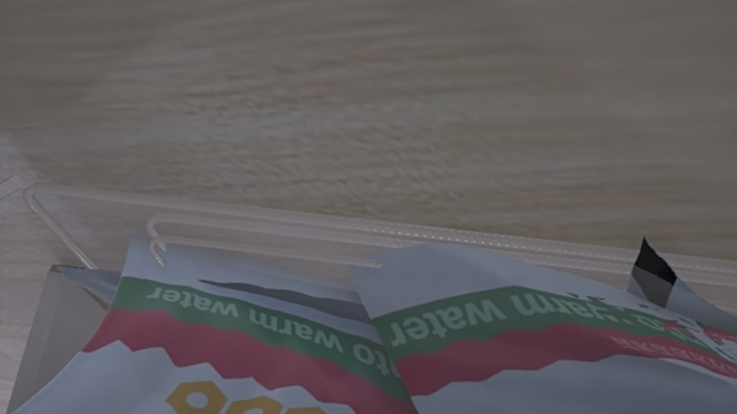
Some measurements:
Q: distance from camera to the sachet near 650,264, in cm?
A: 6.9 centimeters
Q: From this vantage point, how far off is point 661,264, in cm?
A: 6.8 centimeters
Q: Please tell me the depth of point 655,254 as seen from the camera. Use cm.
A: 6.8 centimeters
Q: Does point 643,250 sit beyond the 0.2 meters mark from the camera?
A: No
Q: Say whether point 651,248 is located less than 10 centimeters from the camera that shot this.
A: Yes
